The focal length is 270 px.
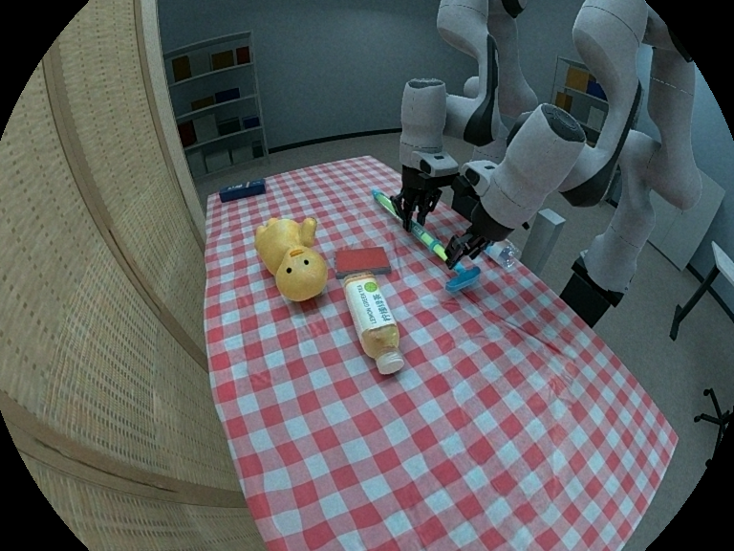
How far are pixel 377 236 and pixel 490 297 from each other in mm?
311

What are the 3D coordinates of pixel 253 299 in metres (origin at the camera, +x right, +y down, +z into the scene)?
(-0.233, 0.050, 0.520)

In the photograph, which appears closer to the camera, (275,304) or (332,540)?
(332,540)

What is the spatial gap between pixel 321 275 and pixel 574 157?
0.431 metres

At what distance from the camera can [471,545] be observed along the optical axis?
204mm

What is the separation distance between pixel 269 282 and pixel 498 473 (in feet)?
1.816

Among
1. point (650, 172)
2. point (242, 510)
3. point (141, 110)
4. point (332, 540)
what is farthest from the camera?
point (242, 510)

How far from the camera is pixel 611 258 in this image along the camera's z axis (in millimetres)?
467

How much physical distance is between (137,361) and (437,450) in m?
0.610

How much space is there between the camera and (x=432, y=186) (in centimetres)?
48.1

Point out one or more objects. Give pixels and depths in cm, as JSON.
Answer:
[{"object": "dark blue box", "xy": [248, 190], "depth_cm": 84.2}, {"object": "yellow duck toy", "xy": [291, 241], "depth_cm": 50.2}, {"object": "long toy", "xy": [469, 275], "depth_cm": 51.2}, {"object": "tea bottle", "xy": [367, 311], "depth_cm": 42.6}]

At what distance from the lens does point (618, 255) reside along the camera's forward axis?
446 mm

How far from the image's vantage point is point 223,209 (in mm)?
809

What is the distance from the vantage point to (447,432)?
33.3 centimetres

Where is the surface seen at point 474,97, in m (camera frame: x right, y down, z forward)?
(0.329, -0.545, 0.653)

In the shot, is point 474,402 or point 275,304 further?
point 275,304

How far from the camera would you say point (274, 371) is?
0.407 m

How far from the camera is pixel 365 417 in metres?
0.355
